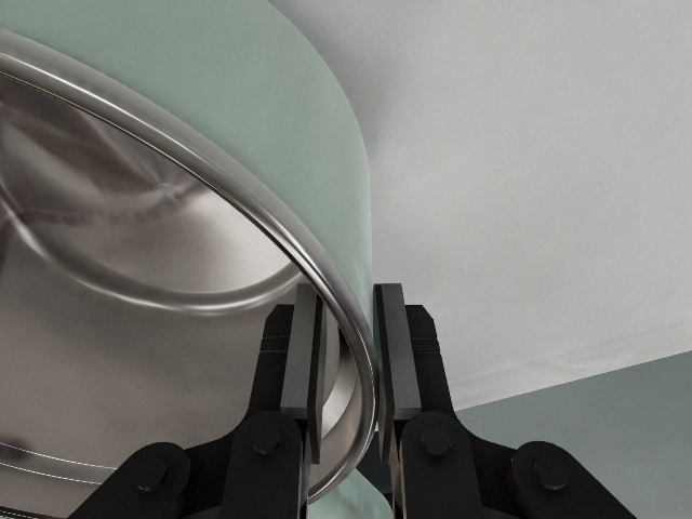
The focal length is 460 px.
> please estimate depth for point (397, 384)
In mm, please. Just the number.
91
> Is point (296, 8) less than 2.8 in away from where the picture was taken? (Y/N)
N.
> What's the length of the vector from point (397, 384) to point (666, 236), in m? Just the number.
0.183
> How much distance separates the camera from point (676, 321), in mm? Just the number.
245
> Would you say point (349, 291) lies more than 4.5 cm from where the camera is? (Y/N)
Y.
